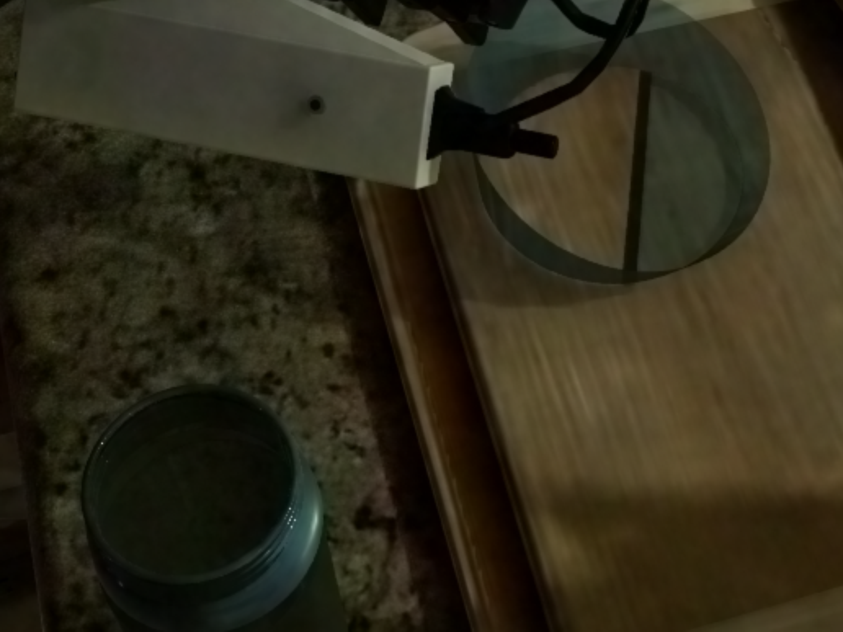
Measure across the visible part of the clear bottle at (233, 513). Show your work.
Actual size ≈ 6.8 cm
Edges: (88, 544), (321, 496)
Size in pixels = √((321 − 88)² + (544 − 496)²) = 238 px
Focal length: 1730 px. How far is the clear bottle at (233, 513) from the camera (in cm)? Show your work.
Depth = focal length × actual size ÷ size in pixels = 1730 × 6.8 ÷ 238 = 49.4 cm
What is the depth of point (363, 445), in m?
0.731
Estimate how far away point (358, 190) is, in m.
0.786
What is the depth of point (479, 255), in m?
0.746
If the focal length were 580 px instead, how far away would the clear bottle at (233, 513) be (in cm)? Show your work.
Depth = focal length × actual size ÷ size in pixels = 580 × 6.8 ÷ 238 = 16.6 cm
